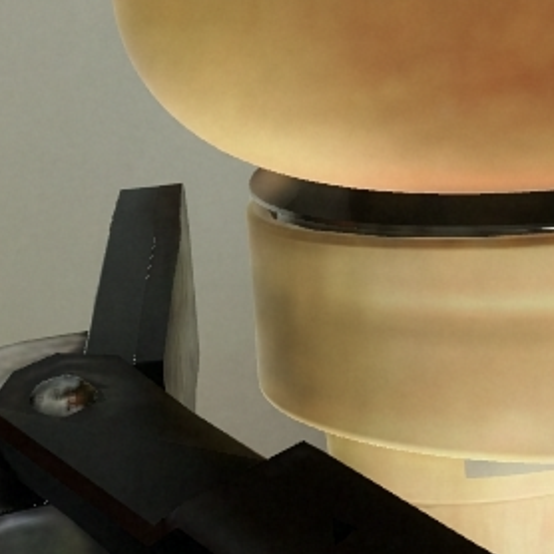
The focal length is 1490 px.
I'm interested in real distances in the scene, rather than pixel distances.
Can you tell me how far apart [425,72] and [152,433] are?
0.118 ft

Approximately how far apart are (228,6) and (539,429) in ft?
0.154

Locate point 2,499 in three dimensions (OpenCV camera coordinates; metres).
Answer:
(-0.020, 0.016, 0.111)

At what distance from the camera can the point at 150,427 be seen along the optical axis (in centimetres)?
10.8

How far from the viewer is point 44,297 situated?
960 millimetres

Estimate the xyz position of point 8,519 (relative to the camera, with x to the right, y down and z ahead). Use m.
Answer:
(-0.020, 0.018, 0.110)

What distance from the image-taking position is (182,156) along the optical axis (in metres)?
1.020

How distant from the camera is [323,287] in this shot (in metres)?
0.145

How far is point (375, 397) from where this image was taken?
0.469 ft

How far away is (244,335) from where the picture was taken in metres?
1.078

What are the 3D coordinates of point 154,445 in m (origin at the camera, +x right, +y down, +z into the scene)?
(-0.009, 0.012, 0.106)

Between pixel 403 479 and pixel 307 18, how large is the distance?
4.9 centimetres

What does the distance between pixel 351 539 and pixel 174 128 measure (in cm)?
93.3

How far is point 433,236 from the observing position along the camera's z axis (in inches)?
5.35

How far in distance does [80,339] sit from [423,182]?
3.3cm

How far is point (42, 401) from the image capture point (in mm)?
112

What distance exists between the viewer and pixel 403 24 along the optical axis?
11.7 cm
